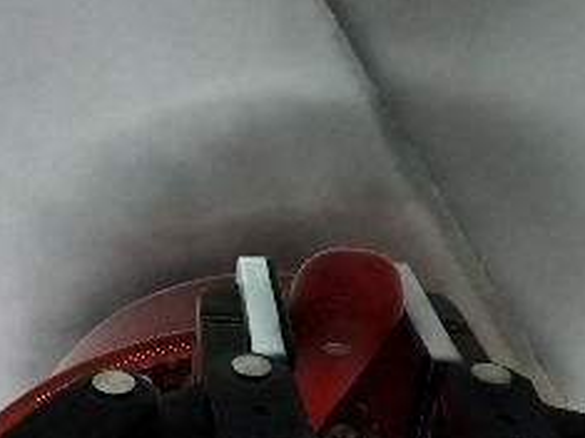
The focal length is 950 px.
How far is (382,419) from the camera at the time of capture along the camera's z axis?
0.506 feet

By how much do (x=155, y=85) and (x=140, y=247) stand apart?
0.155 feet

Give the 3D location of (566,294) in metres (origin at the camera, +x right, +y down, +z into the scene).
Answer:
(0.075, 0.021, 0.270)

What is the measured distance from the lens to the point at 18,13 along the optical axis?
201mm

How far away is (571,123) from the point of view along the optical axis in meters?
0.237

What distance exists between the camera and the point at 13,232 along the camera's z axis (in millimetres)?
236

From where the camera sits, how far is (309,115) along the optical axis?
0.734ft

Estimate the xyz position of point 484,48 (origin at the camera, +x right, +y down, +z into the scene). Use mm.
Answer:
(43, -38, 223)

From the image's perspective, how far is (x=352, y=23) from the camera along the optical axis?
216mm

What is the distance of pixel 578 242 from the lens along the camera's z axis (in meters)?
0.259

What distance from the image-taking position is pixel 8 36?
20.4 cm

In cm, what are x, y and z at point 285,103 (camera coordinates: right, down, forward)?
(-0.2, -2.6, 22.1)

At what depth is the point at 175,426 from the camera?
121mm
